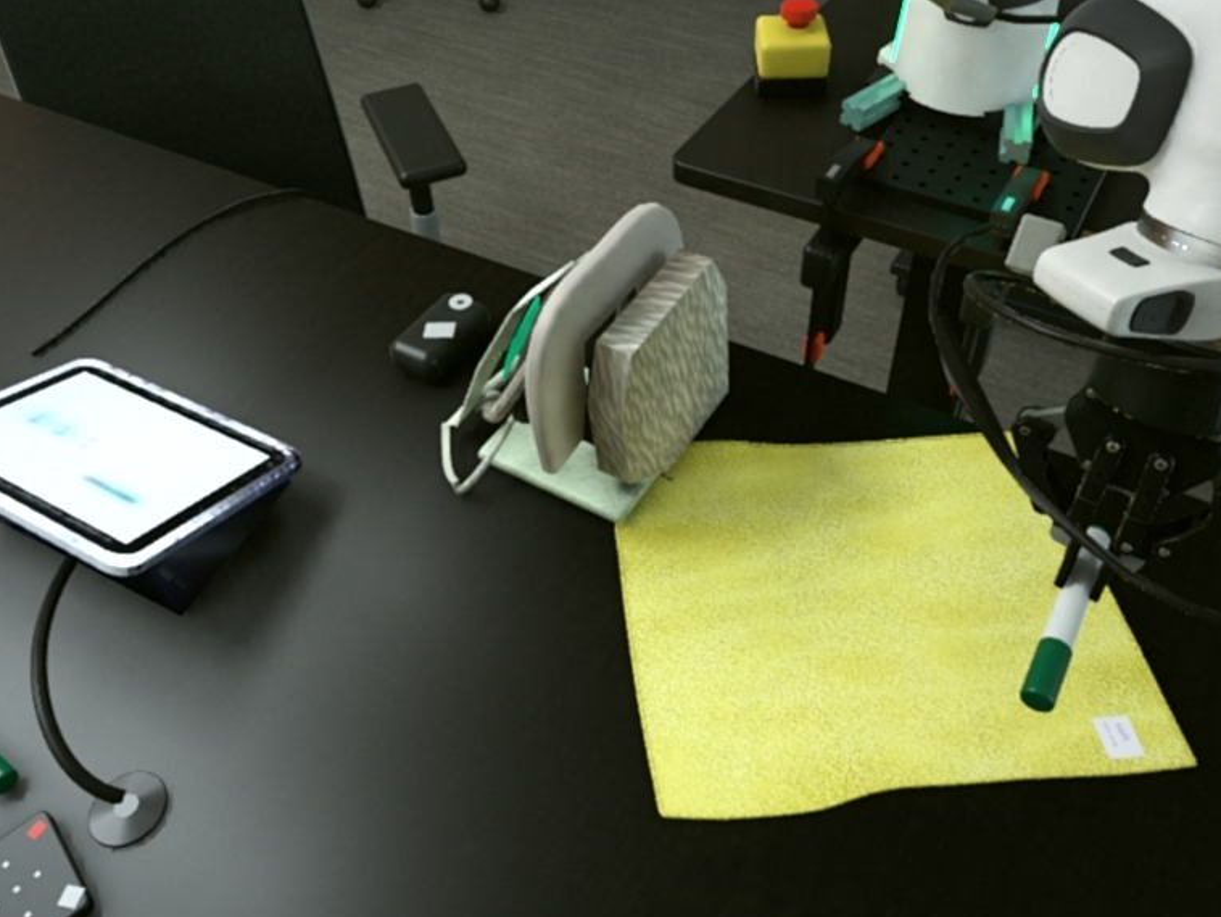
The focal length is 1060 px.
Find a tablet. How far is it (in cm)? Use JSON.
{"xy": [94, 490], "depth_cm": 82.1}
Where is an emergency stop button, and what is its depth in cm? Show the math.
Position in the image: (780, 57)
Edges: (755, 47), (830, 47)
Apparent size = 830 − 755 = 75 px
True size ≈ 7.7 cm
Distance from the camera = focal length × true size / apparent size = 1060 × 7.7 / 75 = 108.8 cm
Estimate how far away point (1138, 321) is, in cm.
50.2
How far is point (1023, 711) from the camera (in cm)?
74.9
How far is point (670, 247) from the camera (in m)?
0.879
